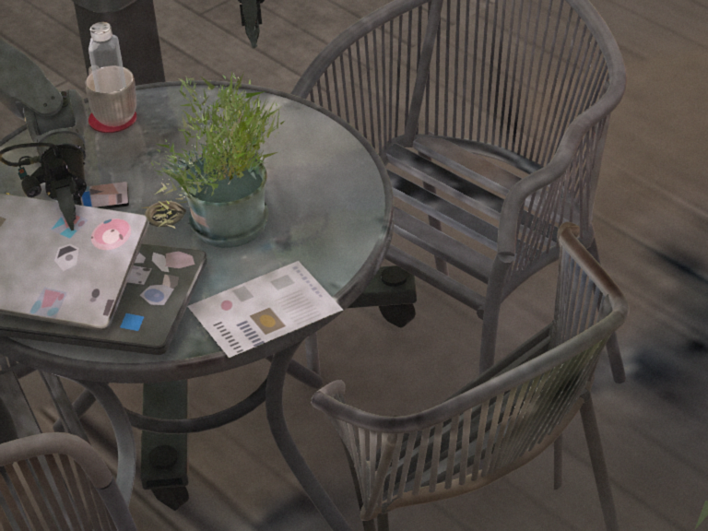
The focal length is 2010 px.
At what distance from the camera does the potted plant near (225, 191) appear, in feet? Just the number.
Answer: 11.0
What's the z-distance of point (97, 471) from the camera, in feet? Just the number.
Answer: 10.2
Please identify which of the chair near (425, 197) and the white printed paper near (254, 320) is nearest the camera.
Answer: white printed paper
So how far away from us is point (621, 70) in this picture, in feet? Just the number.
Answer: 12.1
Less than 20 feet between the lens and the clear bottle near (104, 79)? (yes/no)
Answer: Yes
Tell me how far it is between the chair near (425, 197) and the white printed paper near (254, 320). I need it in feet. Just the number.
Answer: 2.5
